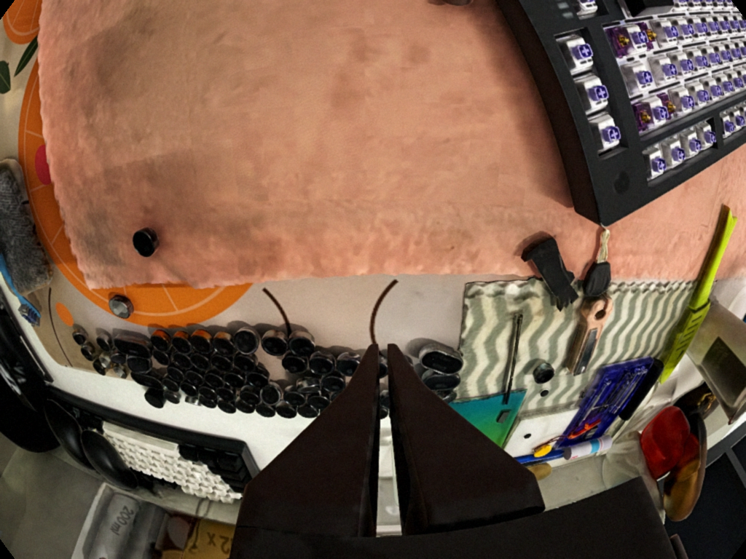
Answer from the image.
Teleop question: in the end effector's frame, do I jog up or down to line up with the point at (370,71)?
Shift up.
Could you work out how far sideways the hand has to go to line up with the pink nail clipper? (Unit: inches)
About 5.7 inches to the right, I think.
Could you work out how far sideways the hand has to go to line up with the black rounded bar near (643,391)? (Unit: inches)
About 10.5 inches to the right, I think.
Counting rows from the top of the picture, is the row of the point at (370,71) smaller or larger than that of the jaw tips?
The row number is smaller for the point at (370,71).
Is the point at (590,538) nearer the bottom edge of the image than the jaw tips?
Yes.
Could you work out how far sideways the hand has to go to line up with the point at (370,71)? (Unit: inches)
About 0.2 inches to the left, I think.
